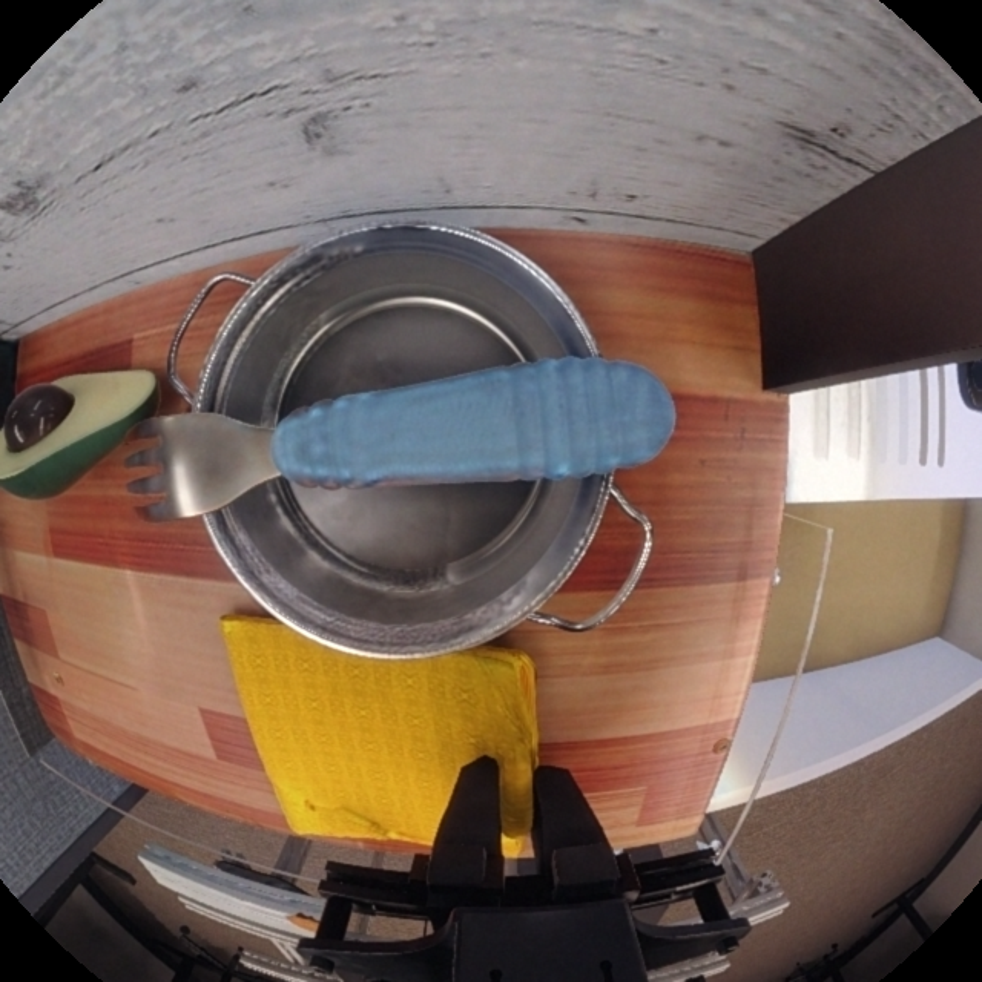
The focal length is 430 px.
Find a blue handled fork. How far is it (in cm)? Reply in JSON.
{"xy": [542, 439], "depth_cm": 7.8}
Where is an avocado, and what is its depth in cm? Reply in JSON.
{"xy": [85, 410], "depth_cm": 9.6}
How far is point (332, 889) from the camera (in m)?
0.07
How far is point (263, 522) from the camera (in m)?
0.10
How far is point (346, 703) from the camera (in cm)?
12.3
